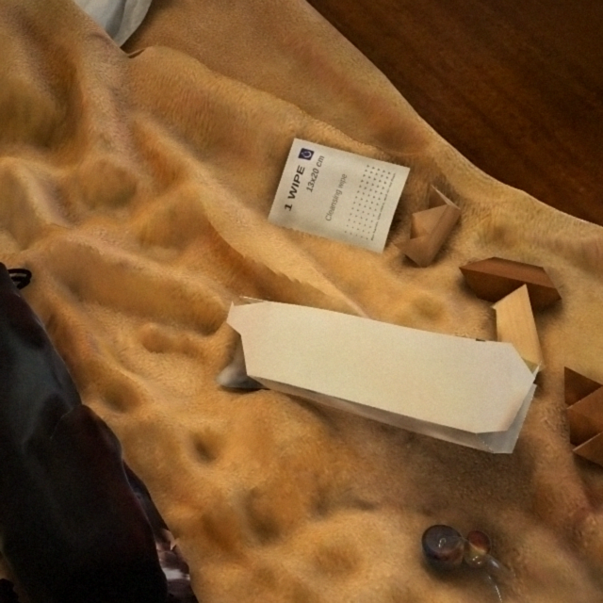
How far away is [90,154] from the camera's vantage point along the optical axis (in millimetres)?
1285

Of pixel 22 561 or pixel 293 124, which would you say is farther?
pixel 293 124

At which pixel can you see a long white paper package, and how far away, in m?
(442, 368), 1.104 m

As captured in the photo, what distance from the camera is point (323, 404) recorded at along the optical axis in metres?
1.159

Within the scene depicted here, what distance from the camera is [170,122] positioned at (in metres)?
1.315

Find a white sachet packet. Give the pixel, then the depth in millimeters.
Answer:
(318, 189), 1266 millimeters

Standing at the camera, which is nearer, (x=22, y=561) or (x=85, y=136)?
(x=22, y=561)

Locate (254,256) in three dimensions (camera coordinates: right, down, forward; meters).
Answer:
(-0.029, -0.028, 1.222)

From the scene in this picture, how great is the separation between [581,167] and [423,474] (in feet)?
0.900

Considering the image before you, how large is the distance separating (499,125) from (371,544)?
13.98 inches

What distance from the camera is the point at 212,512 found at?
43.80 inches

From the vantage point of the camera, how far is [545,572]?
1.090 metres

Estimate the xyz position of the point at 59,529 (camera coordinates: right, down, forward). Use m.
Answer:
(-0.133, 0.125, 1.071)

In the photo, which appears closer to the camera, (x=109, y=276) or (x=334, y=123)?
(x=109, y=276)

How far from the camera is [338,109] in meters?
1.334

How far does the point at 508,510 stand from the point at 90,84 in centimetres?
41.4

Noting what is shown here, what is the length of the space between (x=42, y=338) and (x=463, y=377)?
245 millimetres

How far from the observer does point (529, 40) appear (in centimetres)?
138.1

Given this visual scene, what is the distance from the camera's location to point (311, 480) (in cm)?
112.4
